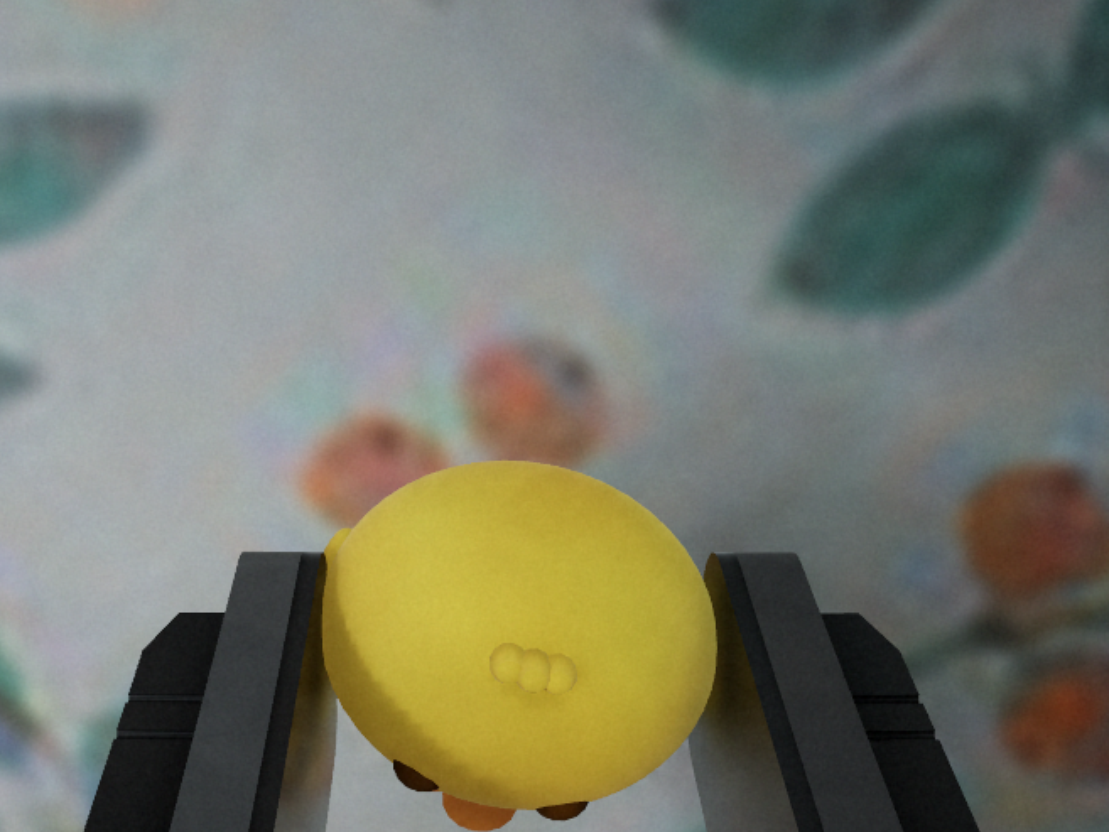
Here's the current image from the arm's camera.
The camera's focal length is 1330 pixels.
The true width of the yellow rounded toy is 3 cm.
